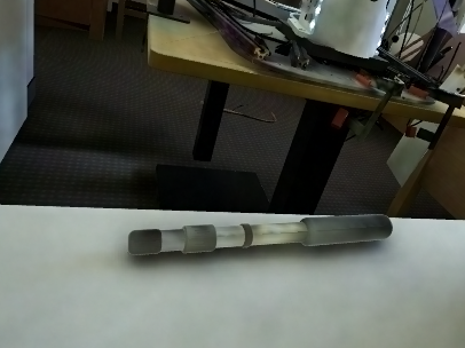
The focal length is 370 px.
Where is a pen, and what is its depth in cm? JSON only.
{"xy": [170, 239], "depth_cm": 15.7}
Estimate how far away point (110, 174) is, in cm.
144.2
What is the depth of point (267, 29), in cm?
86.4
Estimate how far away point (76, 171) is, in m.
1.400
